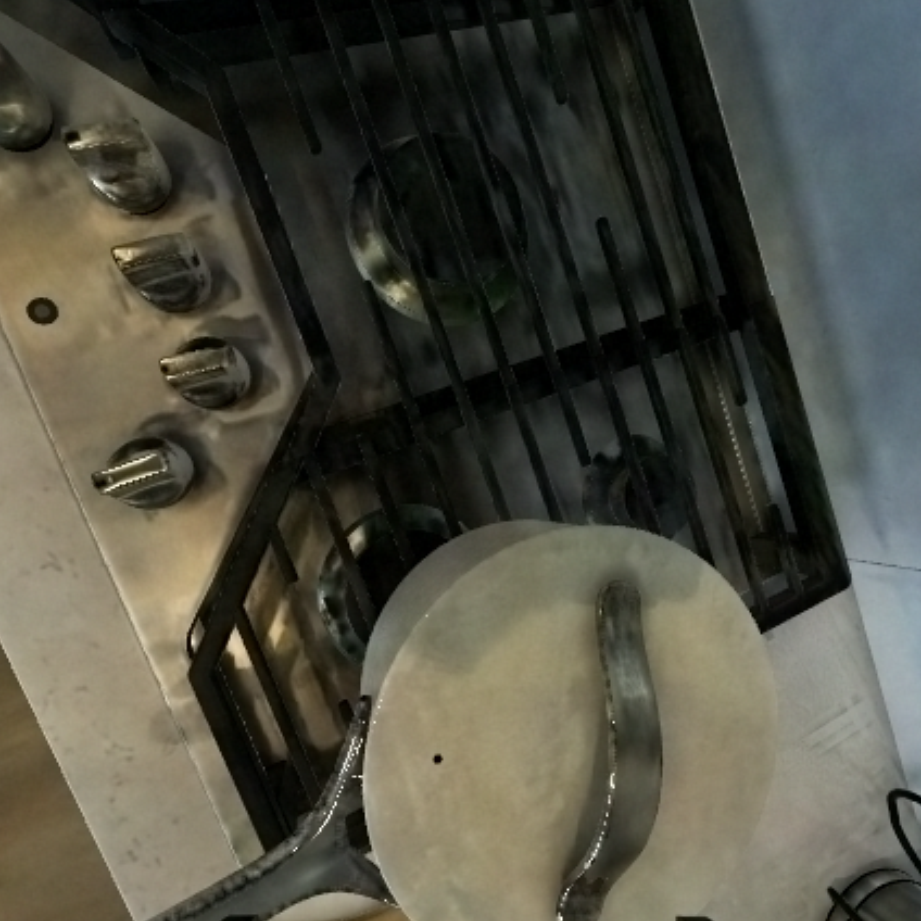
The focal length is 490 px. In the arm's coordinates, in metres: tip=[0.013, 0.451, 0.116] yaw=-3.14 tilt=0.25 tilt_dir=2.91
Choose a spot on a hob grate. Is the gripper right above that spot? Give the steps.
Hob grate: pixel (735, 237)
Where the gripper would land: (411, 729)
Offset right in the picture: about 0.265 m
Offset up in the picture: about 0.284 m
Picture right, in the arm's axes = (cos(yaw), sin(yaw)) = (cos(-3.14), sin(-3.14)) = (-1.000, -0.002)
Picture up, in the arm's axes = (-sin(yaw), cos(yaw)) = (0.002, -1.000)
Move = offset right * picture right + offset up * picture up = 0.265 * (-1.000, -0.002) + 0.284 * (0.002, -1.000) = (-0.264, -0.285) m
New position = tip + move = (0.013, 0.451) + (-0.264, -0.285) = (-0.251, 0.166) m
Length of the move = sqrt((-0.264)^2 + (-0.285)^2) = 0.388 m
Lined up (within 0.02 m)? 0.388 >= 0.02, so no
